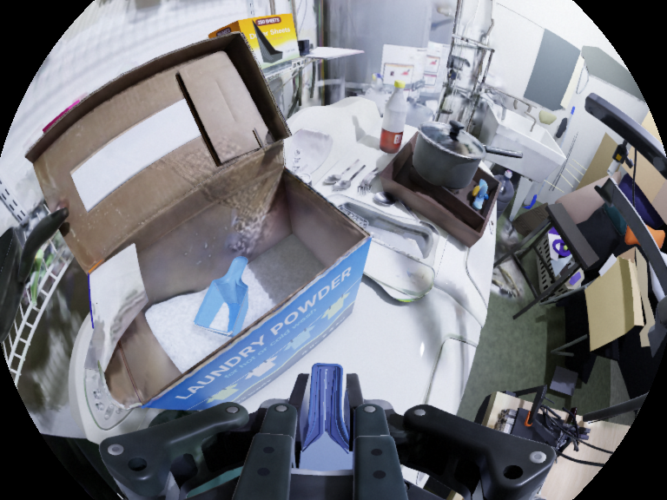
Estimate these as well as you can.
Please estimate how far the cardboard box at [148, 306] lies from pixel [531, 349].
2013 millimetres
Could you check if the light blue scoop at [227, 289] is closer to the camera than 730 millimetres? Reply YES or NO.
YES
How far are the clear elongated container at [399, 268] and the washing machine at [456, 370] from each other?
250 millimetres
What's the extra depth of the clear elongated container at [399, 268] beyond pixel [198, 160]?
255 millimetres
